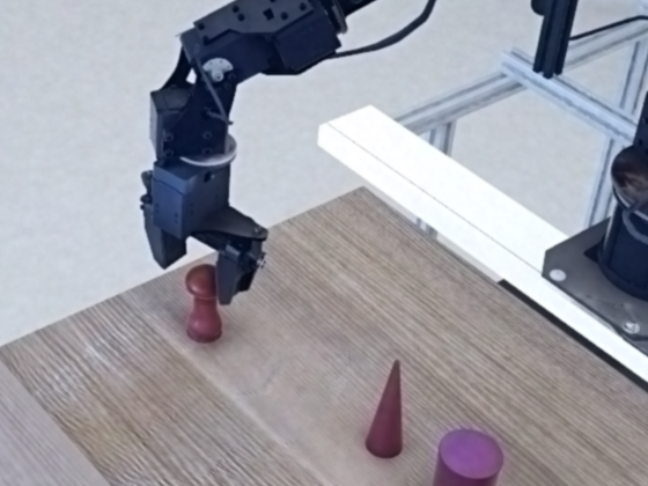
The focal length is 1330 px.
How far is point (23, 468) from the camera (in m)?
0.660
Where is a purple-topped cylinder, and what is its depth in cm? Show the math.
Location: (457, 458)
Edge pixels: (435, 470), (498, 482)
Apparent span = √((498 - 435)² + (482 - 470)²) = 64 px
True span ≈ 3.7 cm
Distance = focal length · true span / apparent span = 1330 · 3.7 / 64 = 76.9 cm
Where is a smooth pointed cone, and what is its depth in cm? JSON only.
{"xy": [388, 434], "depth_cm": 83.5}
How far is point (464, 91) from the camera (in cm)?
125.9
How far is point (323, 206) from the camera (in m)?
1.052
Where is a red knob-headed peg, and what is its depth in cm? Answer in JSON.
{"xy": [200, 328], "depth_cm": 91.5}
